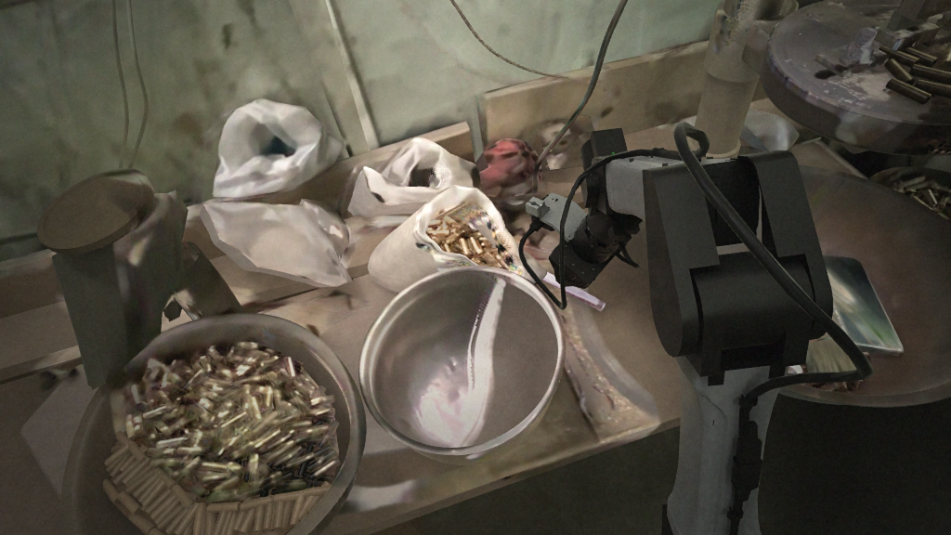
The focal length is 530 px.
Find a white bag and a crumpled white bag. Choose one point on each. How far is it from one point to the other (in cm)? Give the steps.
White bag: pixel (282, 154), depth ≈ 84.4 cm
Crumpled white bag: pixel (271, 239), depth ≈ 75.1 cm
Offset across the image ≈ 14.1 cm
Depth offset = 84.4 - 75.1 = 9.3 cm
Straight-line distance = √(offset across the image² + depth offset²) = √(14.1² + 9.3²) = 16.9 cm
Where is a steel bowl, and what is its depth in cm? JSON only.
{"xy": [445, 368], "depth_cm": 74.6}
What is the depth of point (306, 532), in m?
0.490
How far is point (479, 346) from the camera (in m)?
0.753
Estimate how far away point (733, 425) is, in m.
0.362
